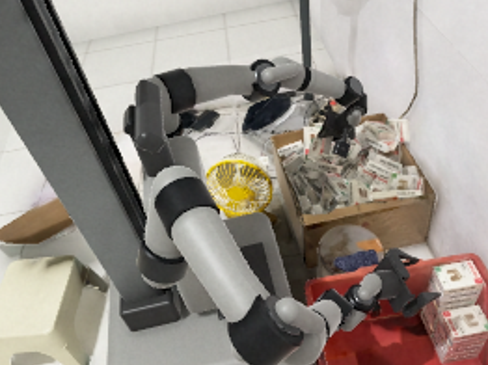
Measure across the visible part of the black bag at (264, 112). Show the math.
True size ≈ 22.1 cm
Edge pixels: (242, 124), (290, 100)
Size in pixels = √((290 - 242)² + (124 - 100)²) = 54 px
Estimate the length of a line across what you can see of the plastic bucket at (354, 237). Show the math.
True size ≈ 16.3 cm
Edge pixels: (318, 254), (379, 241)
Size in pixels = √((379 - 318)² + (254 - 241)²) = 62 px
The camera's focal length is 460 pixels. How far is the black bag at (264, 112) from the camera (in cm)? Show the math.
Depth = focal length × true size / size in pixels = 460 × 22.1 / 54 = 188.3 cm
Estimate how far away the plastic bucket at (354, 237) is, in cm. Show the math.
Depth = focal length × true size / size in pixels = 460 × 16.3 / 62 = 120.9 cm
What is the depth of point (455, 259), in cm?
109.2
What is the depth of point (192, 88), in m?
0.939
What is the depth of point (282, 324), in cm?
58.9
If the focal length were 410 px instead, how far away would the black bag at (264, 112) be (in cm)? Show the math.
Depth = focal length × true size / size in pixels = 410 × 22.1 / 54 = 167.8 cm
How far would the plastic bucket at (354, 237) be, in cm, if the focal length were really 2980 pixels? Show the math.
Depth = focal length × true size / size in pixels = 2980 × 16.3 / 62 = 783.5 cm
